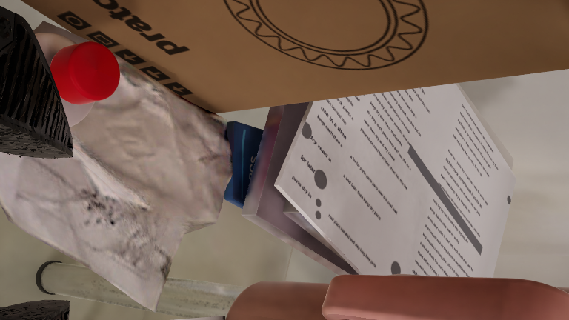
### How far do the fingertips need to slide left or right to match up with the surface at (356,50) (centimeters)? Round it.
Right by 8 centimeters.

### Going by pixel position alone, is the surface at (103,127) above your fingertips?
Yes.

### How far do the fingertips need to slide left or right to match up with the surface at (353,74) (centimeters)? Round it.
Right by 8 centimeters.

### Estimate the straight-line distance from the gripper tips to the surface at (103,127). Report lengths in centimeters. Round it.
Around 17 centimeters.

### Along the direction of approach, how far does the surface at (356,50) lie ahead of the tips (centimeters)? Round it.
Around 12 centimeters.

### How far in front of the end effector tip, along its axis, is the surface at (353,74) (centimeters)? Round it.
Around 14 centimeters.

